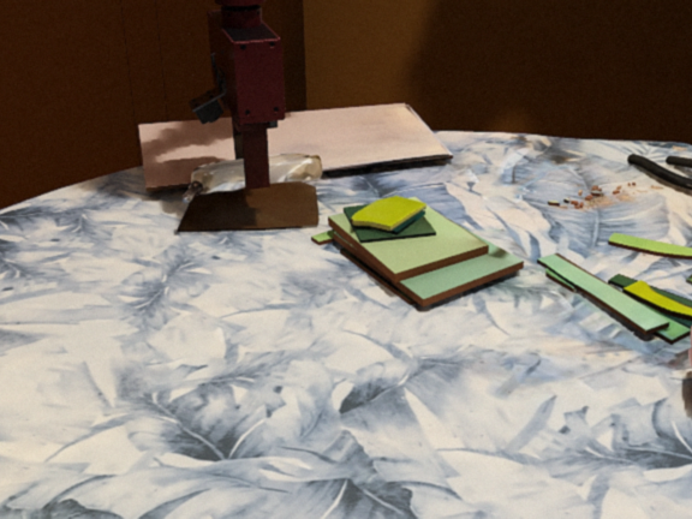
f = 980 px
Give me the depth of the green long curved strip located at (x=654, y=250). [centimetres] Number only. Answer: 88.2
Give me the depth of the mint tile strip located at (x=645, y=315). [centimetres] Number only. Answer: 76.6
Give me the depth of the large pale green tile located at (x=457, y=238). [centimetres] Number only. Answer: 87.2
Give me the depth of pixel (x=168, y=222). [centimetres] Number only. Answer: 96.6
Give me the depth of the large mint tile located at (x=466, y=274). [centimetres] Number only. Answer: 82.9
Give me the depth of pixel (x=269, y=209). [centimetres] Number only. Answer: 98.2
